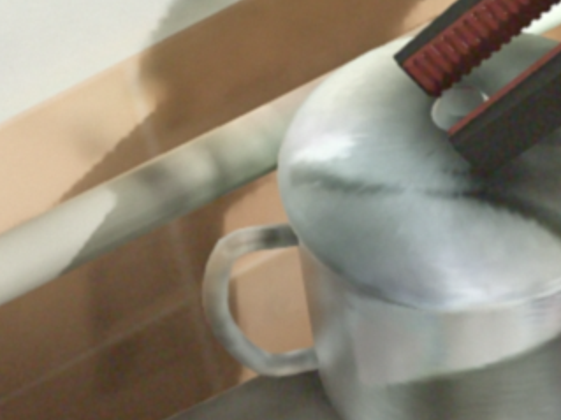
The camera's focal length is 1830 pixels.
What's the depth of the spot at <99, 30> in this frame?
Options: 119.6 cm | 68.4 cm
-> 68.4 cm
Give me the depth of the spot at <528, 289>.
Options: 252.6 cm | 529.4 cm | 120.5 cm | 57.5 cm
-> 57.5 cm
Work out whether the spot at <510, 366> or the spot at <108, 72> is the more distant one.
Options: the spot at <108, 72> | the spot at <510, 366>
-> the spot at <108, 72>
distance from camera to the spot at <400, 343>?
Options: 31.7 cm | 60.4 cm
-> 60.4 cm
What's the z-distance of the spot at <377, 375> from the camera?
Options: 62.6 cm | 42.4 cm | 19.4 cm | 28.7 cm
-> 62.6 cm
